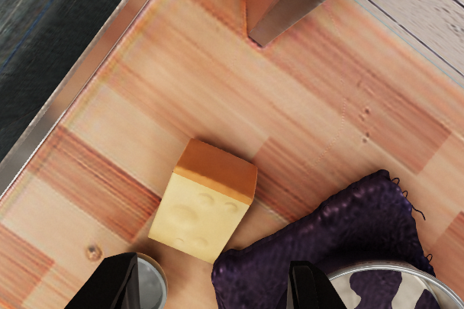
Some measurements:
1. I'd like to know the vertical offset, gripper frame, from my fingers' line to point (138, 51). I need it in millimeters. Just the number. Use signs: + is down.
-61
2. Report the distance the cheese block lies ahead of the fingertips along the gripper's heading. I need it in millimeters. Just the number.
60
3. How far do I need to slide sideways to line up with the cheese block (millimeters)? Just the number. Count right as positive.
-10
